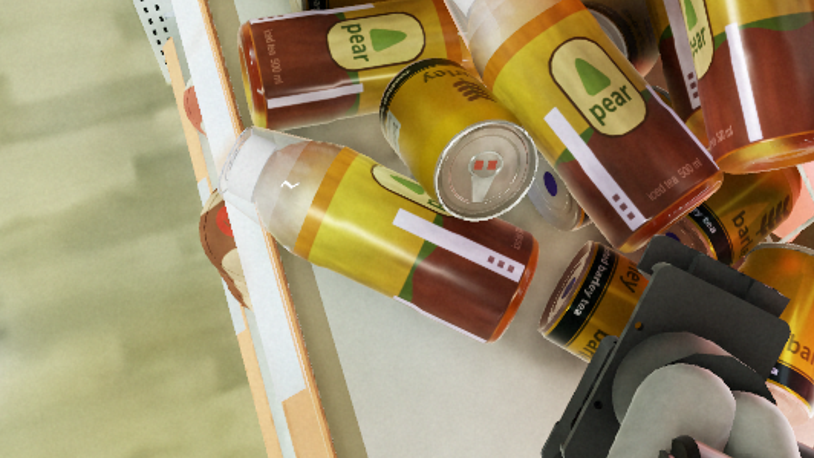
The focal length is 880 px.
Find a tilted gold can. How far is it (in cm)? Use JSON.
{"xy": [447, 155], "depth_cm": 46.7}
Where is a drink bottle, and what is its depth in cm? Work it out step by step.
Location: (337, 196)
Endpoints: (226, 157), (524, 296)
Apparent span = √((524 - 226)² + (296 - 157)²) = 329 px
Real span ≈ 18.5 cm
Depth = focal length × real span / apparent span = 880 × 18.5 / 329 = 49.5 cm
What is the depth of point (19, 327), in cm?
145.2
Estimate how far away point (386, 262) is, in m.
0.494
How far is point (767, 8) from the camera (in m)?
0.422
